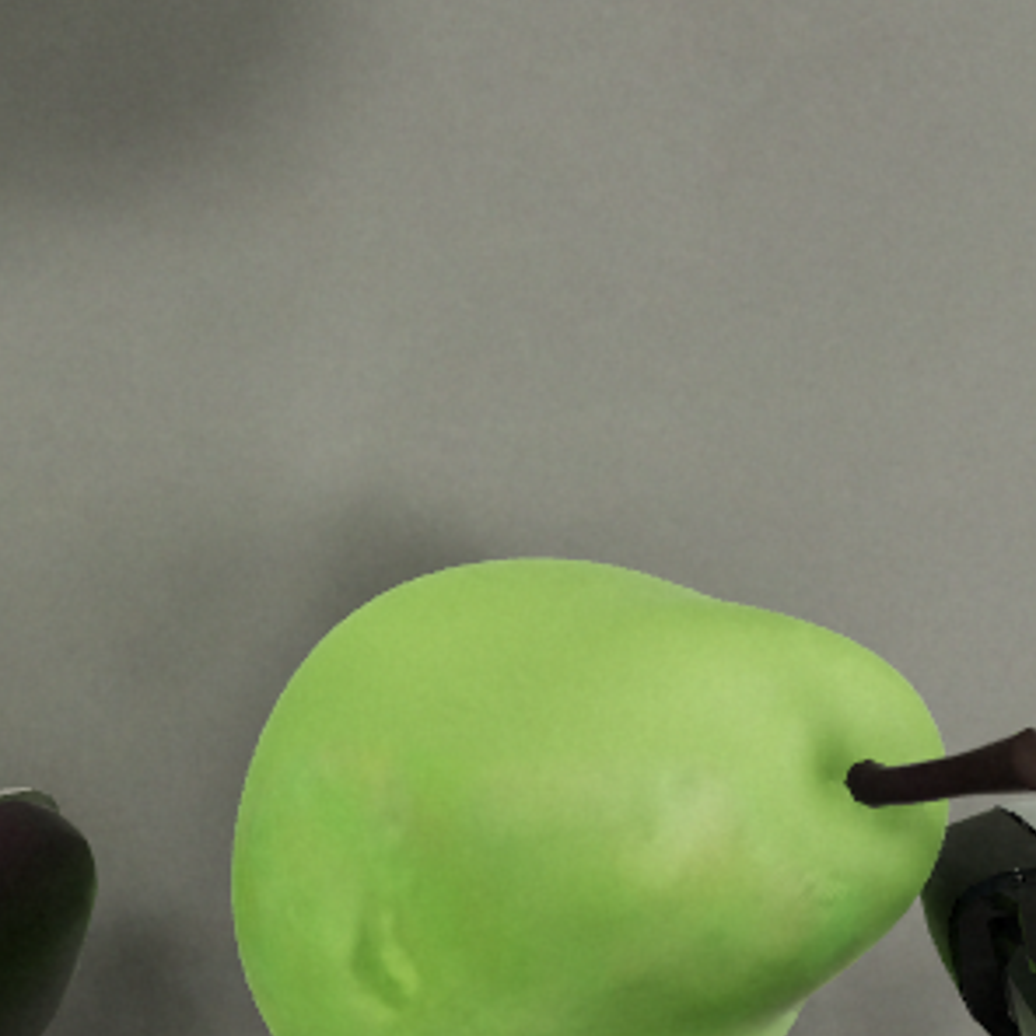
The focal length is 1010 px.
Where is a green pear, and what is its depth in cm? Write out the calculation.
Location: (425, 901)
Endpoints: (380, 595), (790, 1028)
Span in pixels = sqrt((790 - 380)^2 + (1028 - 595)^2) = 596 px
True span ≈ 6.1 cm
Depth = focal length * true span / span in pixels = 1010 * 6.1 / 596 = 10.3 cm
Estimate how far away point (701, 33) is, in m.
0.198
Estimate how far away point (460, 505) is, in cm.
16.9
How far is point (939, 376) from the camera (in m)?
0.189
